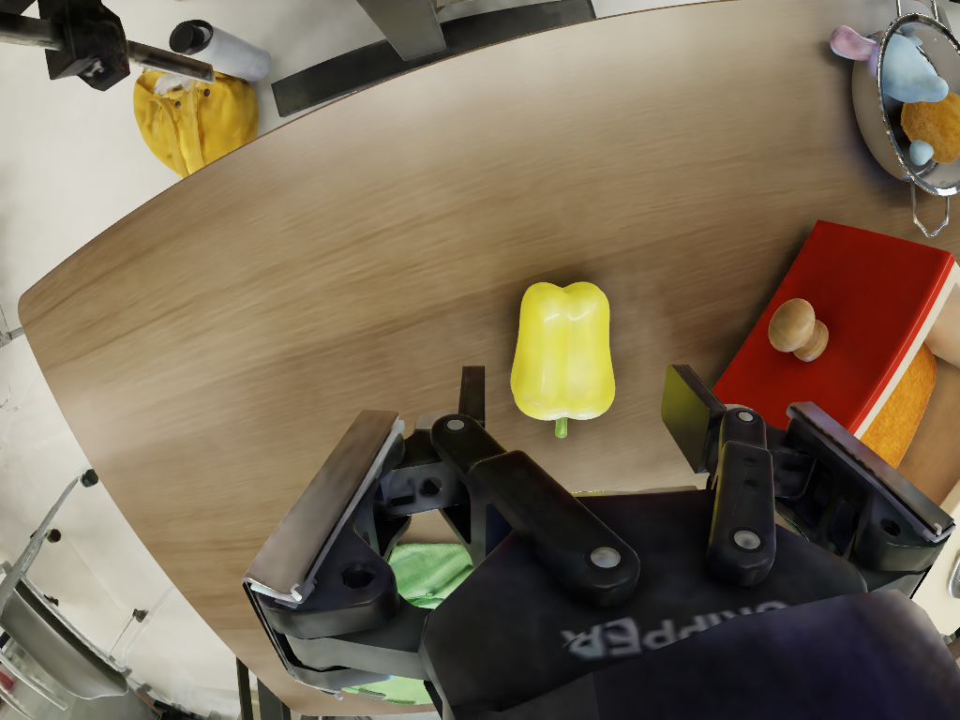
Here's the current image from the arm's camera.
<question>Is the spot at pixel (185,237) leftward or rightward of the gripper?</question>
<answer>left</answer>
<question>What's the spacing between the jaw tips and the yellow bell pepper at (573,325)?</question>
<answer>3.1 cm</answer>
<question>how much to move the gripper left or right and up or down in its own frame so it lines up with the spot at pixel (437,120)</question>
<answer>left by 5.2 cm, up by 9.4 cm</answer>
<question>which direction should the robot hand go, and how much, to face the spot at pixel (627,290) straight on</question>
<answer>right by 3.6 cm, up by 1.8 cm</answer>
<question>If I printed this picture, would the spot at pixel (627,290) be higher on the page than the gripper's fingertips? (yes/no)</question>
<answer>yes</answer>
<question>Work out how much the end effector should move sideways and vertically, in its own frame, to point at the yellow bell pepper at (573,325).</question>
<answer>right by 0.4 cm, up by 1.2 cm</answer>
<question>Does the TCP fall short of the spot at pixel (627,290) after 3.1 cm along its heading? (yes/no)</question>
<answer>yes</answer>
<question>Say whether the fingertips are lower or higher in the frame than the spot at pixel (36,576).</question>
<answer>higher</answer>
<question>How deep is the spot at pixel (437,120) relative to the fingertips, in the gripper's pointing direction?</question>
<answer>6.8 cm</answer>
